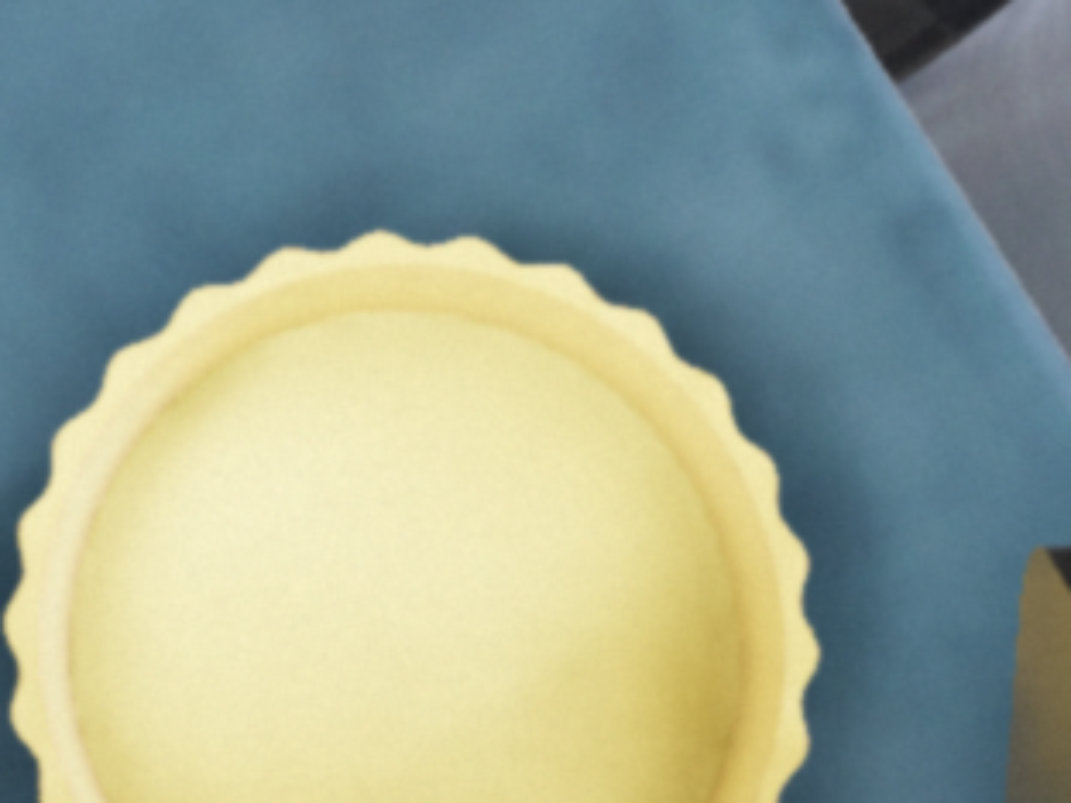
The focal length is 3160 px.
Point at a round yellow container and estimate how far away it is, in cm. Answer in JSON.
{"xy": [314, 756], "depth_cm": 19.4}
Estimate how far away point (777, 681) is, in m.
0.18
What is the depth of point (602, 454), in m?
0.20
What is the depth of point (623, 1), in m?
0.20
